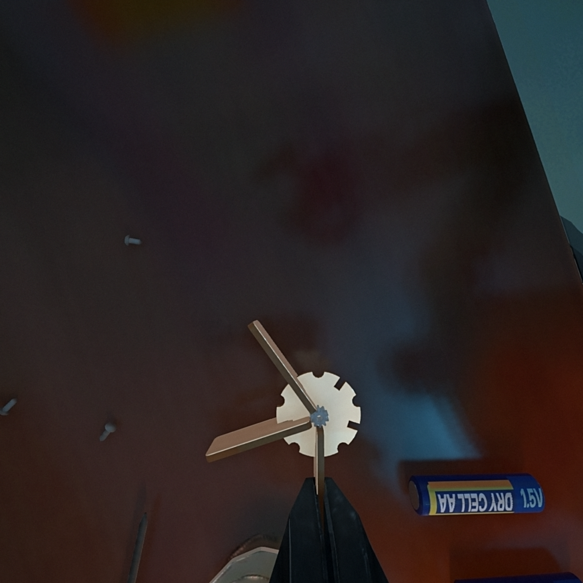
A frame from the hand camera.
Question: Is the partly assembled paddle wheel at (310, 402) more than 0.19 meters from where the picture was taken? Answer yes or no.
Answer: No

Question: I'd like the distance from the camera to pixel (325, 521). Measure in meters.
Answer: 0.097 meters

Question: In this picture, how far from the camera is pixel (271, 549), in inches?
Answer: 5.3 inches

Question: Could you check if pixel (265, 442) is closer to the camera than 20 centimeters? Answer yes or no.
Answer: Yes

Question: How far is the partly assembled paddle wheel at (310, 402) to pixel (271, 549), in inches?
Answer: 3.1 inches

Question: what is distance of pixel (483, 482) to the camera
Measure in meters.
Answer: 0.131 meters

